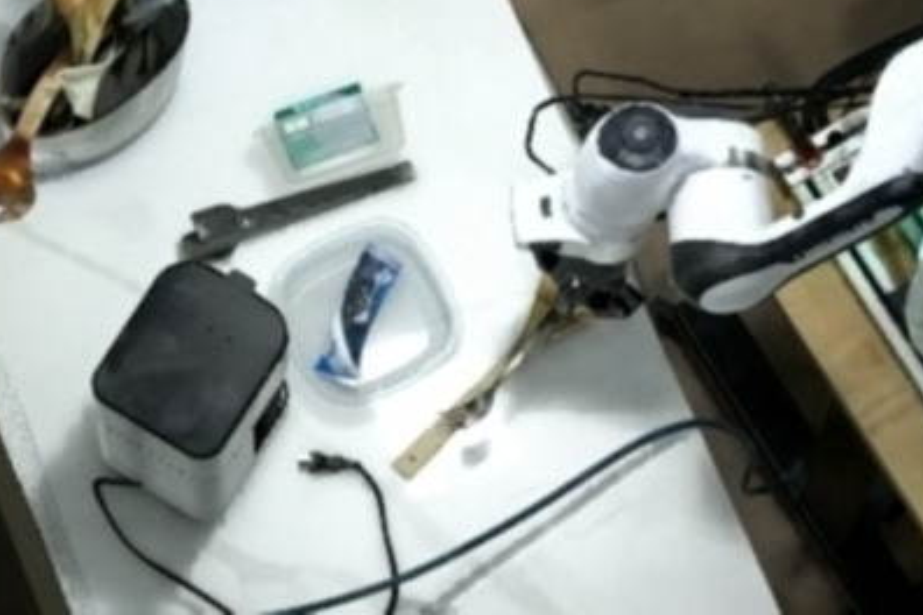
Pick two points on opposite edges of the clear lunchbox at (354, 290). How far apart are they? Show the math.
Physical size: about 17.1 cm
Opposite edges: (327, 235), (404, 388)
Size in the image = sqrt((404 - 327)^2 + (388 - 235)^2) = 171 px
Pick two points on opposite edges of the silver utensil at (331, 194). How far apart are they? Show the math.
Physical size: about 23.9 cm
Opposite edges: (183, 244), (412, 168)
Size in the image = sqrt((412 - 183)^2 + (244 - 168)^2) = 241 px
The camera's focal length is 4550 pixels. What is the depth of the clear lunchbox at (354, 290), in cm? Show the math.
Distance = focal length * physical size / size in the image = 4550 * 17.1 / 171 = 455.0 cm
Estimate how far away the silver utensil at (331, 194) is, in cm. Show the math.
Distance = focal length * physical size / size in the image = 4550 * 23.9 / 241 = 451.2 cm
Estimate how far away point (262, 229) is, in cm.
450.4
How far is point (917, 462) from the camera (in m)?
4.636
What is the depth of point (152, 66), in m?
4.554
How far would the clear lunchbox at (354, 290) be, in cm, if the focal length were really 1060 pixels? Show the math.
Distance = focal length * physical size / size in the image = 1060 * 17.1 / 171 = 106.0 cm
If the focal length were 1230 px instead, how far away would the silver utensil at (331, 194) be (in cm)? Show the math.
Distance = focal length * physical size / size in the image = 1230 * 23.9 / 241 = 122.0 cm
